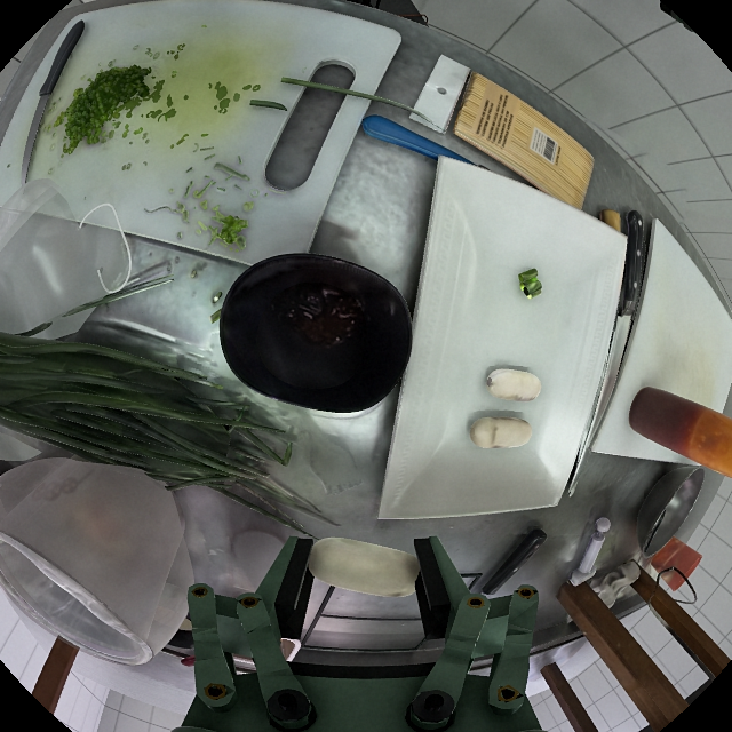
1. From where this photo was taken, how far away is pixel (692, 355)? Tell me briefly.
Close to 314 millimetres.
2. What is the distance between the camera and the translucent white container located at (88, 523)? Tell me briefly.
141 millimetres, roughly.
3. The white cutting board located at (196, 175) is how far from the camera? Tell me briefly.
190 millimetres.
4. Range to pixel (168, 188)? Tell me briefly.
About 188 millimetres.
